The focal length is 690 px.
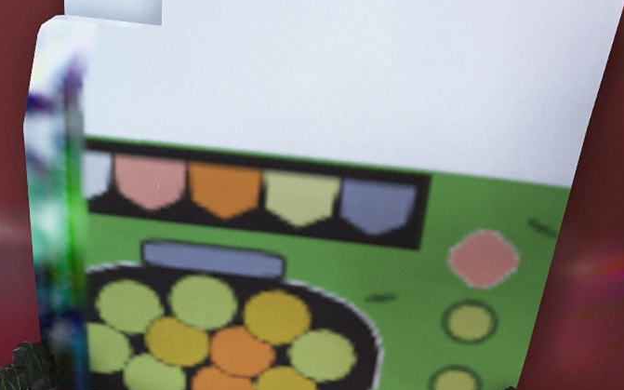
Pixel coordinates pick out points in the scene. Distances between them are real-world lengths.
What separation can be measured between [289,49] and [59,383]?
0.177 feet

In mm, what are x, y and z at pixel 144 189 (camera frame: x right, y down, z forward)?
(-19, -1, 77)

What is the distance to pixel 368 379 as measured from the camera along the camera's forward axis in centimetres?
9.0

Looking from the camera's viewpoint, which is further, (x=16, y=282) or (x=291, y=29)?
(x=16, y=282)

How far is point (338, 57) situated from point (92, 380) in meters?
0.054

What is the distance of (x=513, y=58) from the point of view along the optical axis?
7.0cm

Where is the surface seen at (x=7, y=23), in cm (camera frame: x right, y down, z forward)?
(-4.1, -2.3, 9.0)

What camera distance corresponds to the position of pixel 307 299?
0.084 meters

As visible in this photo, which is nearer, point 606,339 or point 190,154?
point 190,154

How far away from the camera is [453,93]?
2.81 inches

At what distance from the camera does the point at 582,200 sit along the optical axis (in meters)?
0.102

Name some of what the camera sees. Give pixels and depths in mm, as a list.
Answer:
- flat green box (217, 159): 75 mm

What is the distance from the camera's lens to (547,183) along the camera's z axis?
76 mm

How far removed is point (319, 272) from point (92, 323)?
0.029m

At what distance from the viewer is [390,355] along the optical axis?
0.088m

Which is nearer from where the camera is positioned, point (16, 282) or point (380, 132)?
point (380, 132)

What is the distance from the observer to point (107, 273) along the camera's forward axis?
0.083m
